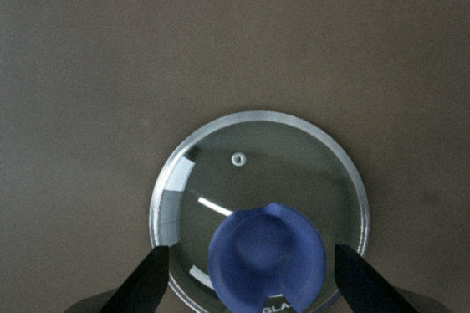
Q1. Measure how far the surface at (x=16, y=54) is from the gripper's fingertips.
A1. Distance is 0.251 metres.

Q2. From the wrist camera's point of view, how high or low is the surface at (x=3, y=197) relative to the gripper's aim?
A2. Target offset 0.013 metres up.

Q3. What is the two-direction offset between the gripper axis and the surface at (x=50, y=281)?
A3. Move the gripper 0.171 metres to the left and 0.058 metres down.

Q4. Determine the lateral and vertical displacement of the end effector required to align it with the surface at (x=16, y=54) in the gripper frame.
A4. The alignment correction needed for the surface at (x=16, y=54) in gripper coordinates is 0.203 metres to the left and 0.138 metres up.

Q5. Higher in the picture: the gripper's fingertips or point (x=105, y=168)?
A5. In the picture, point (x=105, y=168) appears higher than the gripper's fingertips.

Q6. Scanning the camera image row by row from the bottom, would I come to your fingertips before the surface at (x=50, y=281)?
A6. No.

